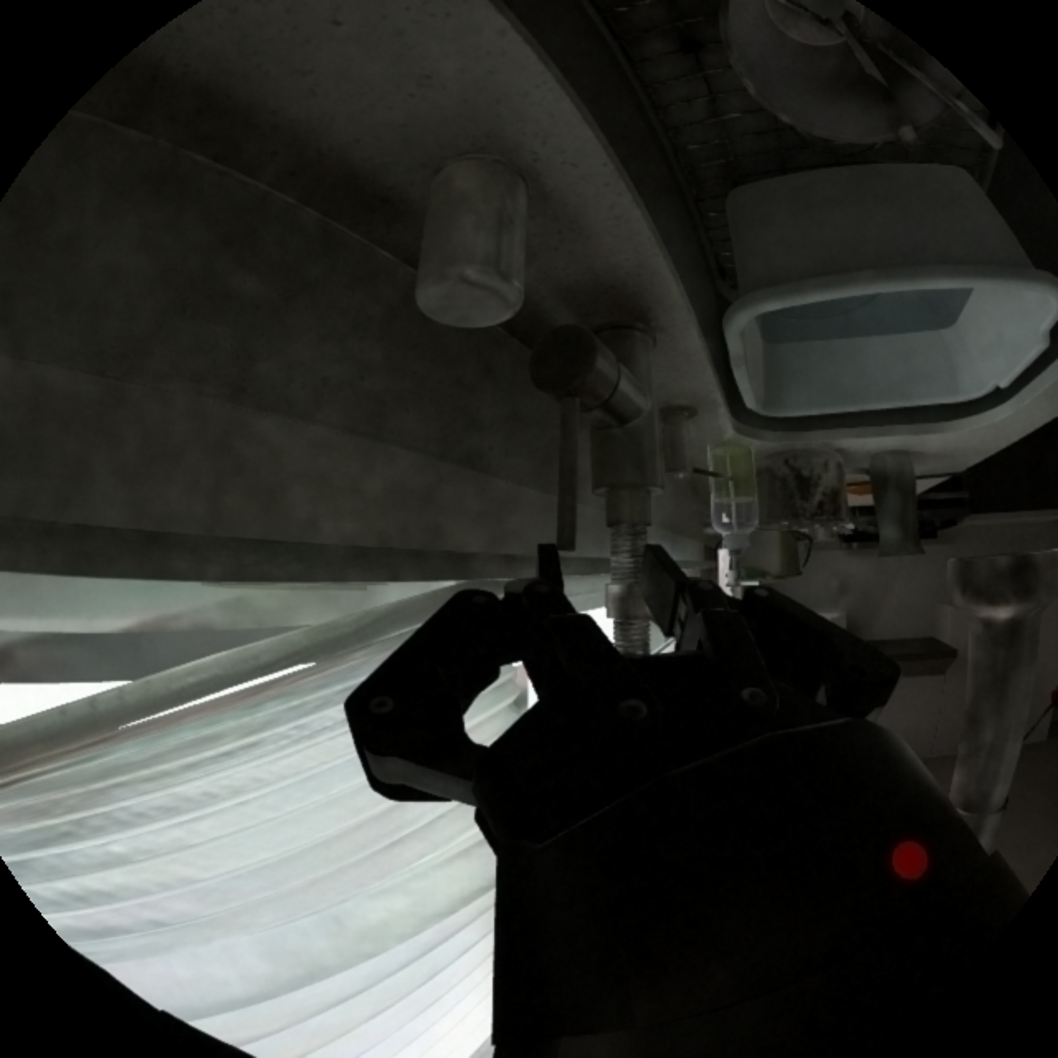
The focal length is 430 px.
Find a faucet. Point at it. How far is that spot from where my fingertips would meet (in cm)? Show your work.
Where the fingertips would meet: at (597, 566), depth ≈ 17.3 cm
Faucet: at (615, 475), depth ≈ 25.9 cm
Ahead = object depth − fingertip depth = 25.9 − 17.3 = 8.6 cm
Right of the fingertips ≈ 2.6 cm
Down from the fingertips ≈ -4.8 cm
Straight-line distance = √(ahead² + right² + down²) = √(8.6² + 2.6² + (-4.8)²) = 10.2 cm
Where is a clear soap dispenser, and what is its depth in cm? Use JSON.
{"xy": [736, 508], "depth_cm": 50.3}
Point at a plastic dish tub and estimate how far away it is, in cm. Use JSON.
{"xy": [890, 243], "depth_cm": 20.5}
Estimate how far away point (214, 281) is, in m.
0.115
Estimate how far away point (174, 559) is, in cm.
9.2
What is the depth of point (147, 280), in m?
0.091
